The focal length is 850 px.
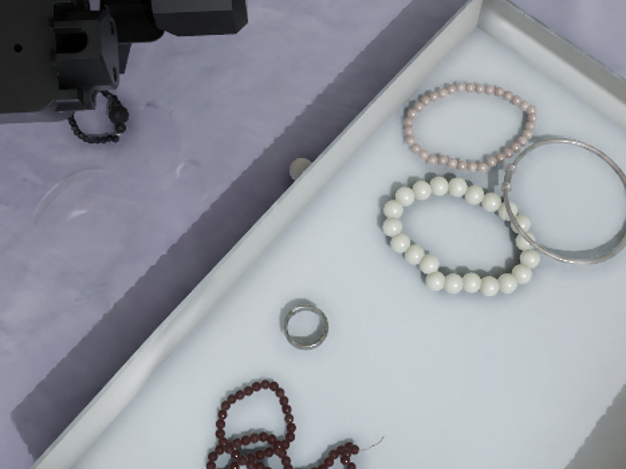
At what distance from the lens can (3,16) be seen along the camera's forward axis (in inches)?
12.68

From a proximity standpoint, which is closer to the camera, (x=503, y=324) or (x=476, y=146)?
(x=503, y=324)

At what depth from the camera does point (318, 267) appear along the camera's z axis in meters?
0.44

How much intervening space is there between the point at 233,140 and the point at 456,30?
13.5cm

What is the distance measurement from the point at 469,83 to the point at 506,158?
47 millimetres

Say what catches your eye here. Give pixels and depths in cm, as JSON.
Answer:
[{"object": "thin metal bangle", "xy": [510, 168], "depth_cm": 44.2}, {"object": "dark red bead necklace", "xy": [223, 445], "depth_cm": 40.3}, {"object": "small bead bracelet", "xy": [421, 153], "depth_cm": 45.2}, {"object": "black bead bracelet", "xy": [118, 115], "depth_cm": 45.6}, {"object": "ring", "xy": [286, 331], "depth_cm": 41.8}, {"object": "white bead bracelet", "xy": [491, 283], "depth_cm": 42.3}]

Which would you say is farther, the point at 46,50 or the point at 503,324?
the point at 503,324

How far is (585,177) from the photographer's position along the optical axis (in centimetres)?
45.4

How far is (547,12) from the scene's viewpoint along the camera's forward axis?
1.615 ft

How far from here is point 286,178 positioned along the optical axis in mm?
456

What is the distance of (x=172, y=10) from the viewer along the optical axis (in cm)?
36.0

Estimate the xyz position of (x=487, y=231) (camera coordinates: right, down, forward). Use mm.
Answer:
(91, -2, 443)

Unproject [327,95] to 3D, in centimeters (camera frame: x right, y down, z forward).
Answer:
(0.8, -7.7, 47.3)

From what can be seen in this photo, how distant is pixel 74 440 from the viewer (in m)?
0.39

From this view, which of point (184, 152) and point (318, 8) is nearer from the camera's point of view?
point (184, 152)

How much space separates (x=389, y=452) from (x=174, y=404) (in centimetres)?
10.5

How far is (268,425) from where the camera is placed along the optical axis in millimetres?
410

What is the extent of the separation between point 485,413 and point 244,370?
0.12 meters
